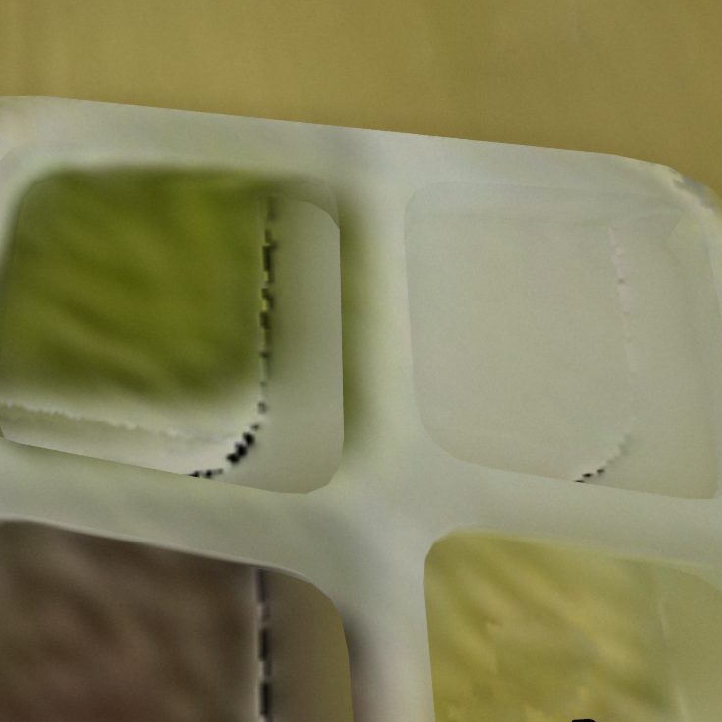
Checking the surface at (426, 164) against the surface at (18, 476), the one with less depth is the surface at (18, 476).
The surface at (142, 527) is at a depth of 12.8 centimeters.
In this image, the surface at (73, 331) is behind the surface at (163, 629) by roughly 2.5 centimeters.
